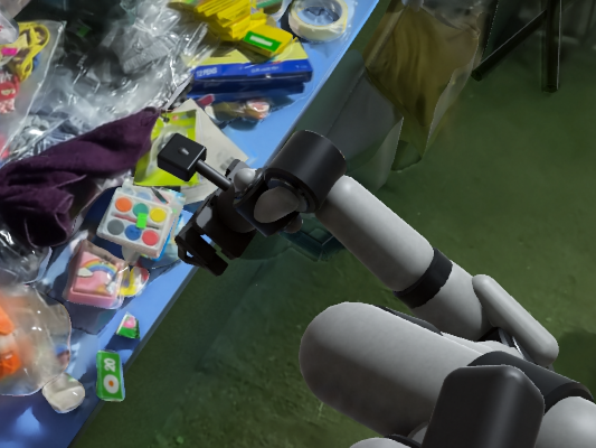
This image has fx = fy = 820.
Input: Compute the depth of the pink rainbow case at (109, 277) in camera coordinates. [cm] Digits only.
Output: 111.3
Input: Quick one: depth of the long dark blue box at (278, 91), in cm? Digits only.
Output: 134.7
Input: Length of the straight line joining the long dark blue box at (278, 91) and the pink rainbow case at (109, 277), in cm? Digits only.
Output: 43.5
Input: For this image, is the purple cloth at (38, 187) less than 88 centimeters away from the camera?
Output: no
